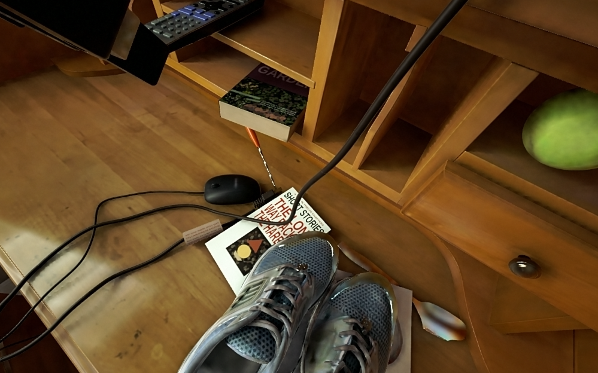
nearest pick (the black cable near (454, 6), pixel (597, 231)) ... black cable near (454, 6)
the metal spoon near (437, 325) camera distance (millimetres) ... 344
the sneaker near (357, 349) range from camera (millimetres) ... 246
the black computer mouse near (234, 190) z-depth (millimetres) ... 413
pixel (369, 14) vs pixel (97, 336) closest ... pixel (369, 14)
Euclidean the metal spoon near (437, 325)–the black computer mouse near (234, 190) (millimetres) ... 382
